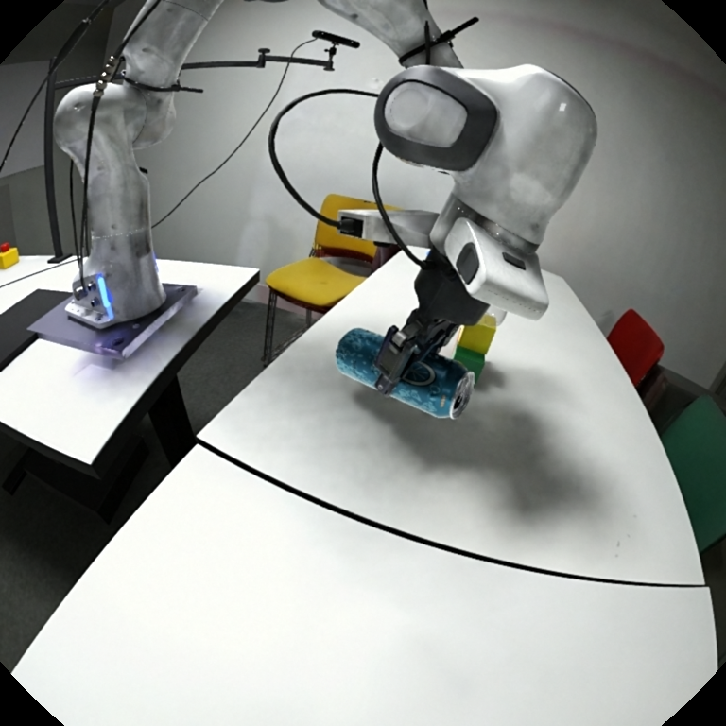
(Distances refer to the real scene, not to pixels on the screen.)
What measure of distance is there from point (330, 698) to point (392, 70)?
6.690 feet

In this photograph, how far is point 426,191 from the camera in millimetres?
1491

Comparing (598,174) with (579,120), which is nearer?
(579,120)

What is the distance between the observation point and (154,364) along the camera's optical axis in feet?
1.331

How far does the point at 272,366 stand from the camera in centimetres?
46.9

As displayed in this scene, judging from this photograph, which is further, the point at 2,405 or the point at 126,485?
the point at 126,485

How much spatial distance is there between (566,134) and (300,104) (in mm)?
1889

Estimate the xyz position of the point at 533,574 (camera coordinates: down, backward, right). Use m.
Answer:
(0.218, -0.251, 0.176)

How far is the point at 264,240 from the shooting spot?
76.89 inches

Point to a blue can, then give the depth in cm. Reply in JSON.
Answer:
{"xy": [423, 389], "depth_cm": 32.5}

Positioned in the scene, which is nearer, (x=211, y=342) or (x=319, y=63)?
(x=319, y=63)

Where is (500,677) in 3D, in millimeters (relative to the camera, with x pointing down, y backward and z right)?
(269, -165, 118)

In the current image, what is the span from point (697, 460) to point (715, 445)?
7.8 centimetres

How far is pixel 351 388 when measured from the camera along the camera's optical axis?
457mm

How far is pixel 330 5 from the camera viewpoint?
187 mm

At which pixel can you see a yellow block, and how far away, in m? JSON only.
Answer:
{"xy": [478, 341], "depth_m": 0.485}

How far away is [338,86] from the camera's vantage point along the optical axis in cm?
129.9

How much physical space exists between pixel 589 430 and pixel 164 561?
0.615 metres

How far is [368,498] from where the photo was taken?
31.5 cm
